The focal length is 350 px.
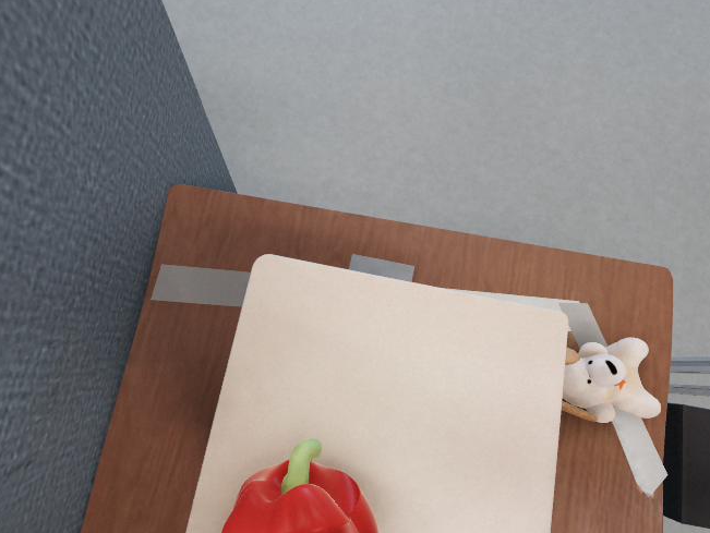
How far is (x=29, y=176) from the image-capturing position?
14.5cm

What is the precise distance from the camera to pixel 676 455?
53.7cm

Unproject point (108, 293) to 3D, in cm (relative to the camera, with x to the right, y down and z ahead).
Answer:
(-16.5, 2.0, 21.1)

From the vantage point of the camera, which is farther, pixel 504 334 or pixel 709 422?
pixel 709 422

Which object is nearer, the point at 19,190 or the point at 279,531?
the point at 279,531

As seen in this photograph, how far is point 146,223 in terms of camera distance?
25.2 cm

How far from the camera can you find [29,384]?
15.1cm

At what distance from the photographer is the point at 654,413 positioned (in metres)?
0.25

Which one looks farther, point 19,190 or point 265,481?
point 19,190

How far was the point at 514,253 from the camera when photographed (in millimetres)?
300

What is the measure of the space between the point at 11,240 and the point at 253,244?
15.0 cm

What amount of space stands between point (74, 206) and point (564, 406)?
32.2cm

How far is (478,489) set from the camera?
15.0cm

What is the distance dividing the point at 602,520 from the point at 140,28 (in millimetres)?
445

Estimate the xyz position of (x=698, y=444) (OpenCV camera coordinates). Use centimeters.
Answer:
(46.6, 25.7, 53.9)

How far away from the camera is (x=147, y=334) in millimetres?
238
